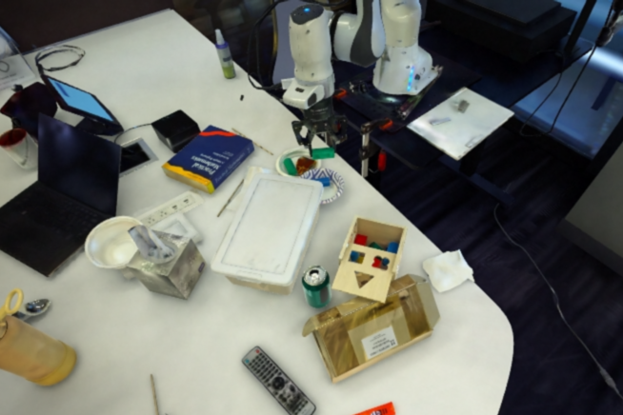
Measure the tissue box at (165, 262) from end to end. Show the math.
True size ≈ 16.9 cm
Edges: (134, 254), (201, 273)
Apparent size = √((201 - 134)² + (273 - 254)²) = 70 px
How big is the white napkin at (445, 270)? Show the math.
True size ≈ 11.2 cm
Edges: (429, 276), (467, 264)
Apparent size = √((467 - 429)² + (276 - 264)²) = 40 px
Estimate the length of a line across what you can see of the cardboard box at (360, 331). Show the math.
True size ≈ 29.0 cm
Edges: (319, 352), (433, 296)
Apparent size = √((433 - 319)² + (352 - 296)²) = 127 px
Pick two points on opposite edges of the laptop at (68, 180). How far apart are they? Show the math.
True size ≈ 40.4 cm
Edges: (26, 264), (92, 134)
Apparent size = √((92 - 26)² + (264 - 134)²) = 146 px
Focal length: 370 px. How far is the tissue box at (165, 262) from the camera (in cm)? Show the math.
Distance from the camera = focal length · true size / apparent size = 370 · 16.9 / 70 = 89.3 cm
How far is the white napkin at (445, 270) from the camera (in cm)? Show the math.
Distance from the camera = focal length · true size / apparent size = 370 · 11.2 / 40 = 103.6 cm
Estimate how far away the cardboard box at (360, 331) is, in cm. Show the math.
Distance from the camera = focal length · true size / apparent size = 370 · 29.0 / 127 = 84.5 cm
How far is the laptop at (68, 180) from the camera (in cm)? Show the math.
Distance from the camera = focal length · true size / apparent size = 370 · 40.4 / 146 = 102.4 cm
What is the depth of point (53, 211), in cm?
112.5
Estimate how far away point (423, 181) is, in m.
2.247
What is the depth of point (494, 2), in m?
1.423
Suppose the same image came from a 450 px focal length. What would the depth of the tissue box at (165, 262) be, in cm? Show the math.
Distance from the camera = focal length · true size / apparent size = 450 · 16.9 / 70 = 108.6 cm
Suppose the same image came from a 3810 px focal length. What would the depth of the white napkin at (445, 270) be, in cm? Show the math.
Distance from the camera = focal length · true size / apparent size = 3810 · 11.2 / 40 = 1066.8 cm
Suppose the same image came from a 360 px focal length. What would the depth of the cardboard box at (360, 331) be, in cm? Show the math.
Distance from the camera = focal length · true size / apparent size = 360 · 29.0 / 127 = 82.2 cm
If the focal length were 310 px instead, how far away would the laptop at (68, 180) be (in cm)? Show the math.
Distance from the camera = focal length · true size / apparent size = 310 · 40.4 / 146 = 85.8 cm
